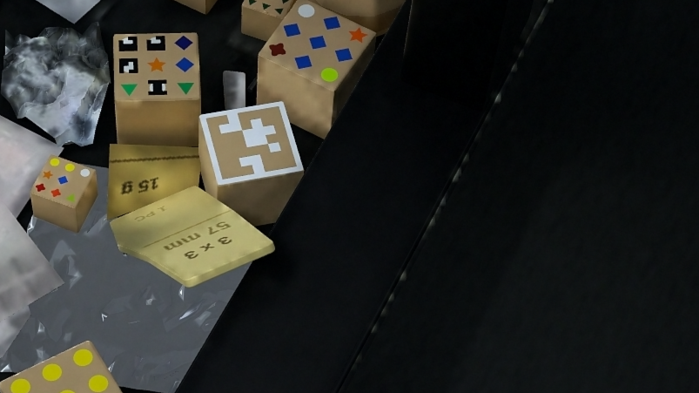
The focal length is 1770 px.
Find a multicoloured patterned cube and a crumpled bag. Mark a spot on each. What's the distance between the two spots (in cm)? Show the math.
Multicoloured patterned cube: at (50, 196), depth ≈ 107.9 cm
Crumpled bag: at (49, 63), depth ≈ 116.3 cm
Gap in the image plane ≈ 9.0 cm
Depth gap = 116.3 - 107.9 = 8.4 cm
Total distance = sqrt(gap in the image plane^2 + depth gap^2) = sqrt(9.0^2 + 8.4^2) = 12.3 cm
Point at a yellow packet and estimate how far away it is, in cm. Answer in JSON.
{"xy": [190, 241], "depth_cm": 102.1}
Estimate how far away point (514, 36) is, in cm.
108.0
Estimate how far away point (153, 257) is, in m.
1.016
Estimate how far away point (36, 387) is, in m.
0.981
